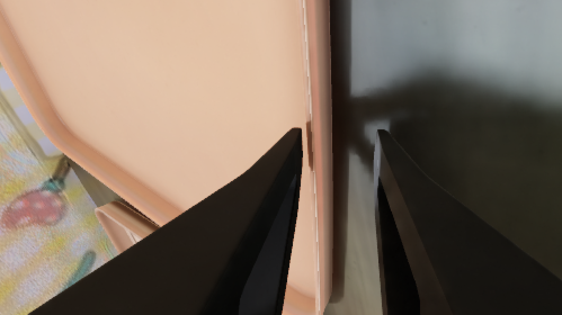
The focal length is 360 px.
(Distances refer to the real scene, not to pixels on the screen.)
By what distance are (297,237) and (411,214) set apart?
13.5cm

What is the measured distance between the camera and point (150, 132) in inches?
9.64

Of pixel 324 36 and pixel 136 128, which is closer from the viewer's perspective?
pixel 324 36

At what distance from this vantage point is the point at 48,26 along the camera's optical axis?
0.846ft

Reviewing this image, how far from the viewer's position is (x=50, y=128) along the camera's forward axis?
0.362 meters

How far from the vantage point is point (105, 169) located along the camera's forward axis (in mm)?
329

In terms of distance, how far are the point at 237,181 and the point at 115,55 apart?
0.561ft

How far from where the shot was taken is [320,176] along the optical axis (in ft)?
0.427

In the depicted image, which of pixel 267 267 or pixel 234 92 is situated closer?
pixel 267 267

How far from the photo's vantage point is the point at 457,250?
5.2cm

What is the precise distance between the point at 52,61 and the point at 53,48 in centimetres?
1.9

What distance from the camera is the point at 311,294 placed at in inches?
8.70

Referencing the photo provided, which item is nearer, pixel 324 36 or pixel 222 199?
pixel 222 199

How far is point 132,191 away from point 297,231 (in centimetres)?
16.6

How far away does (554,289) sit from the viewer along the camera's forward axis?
0.142 ft

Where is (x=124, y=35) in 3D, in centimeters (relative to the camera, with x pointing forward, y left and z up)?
(19.5, 7.6, 6.3)

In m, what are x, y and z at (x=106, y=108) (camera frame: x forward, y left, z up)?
(0.273, 0.114, 0.037)

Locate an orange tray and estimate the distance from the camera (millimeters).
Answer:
(169,10), 155 millimeters
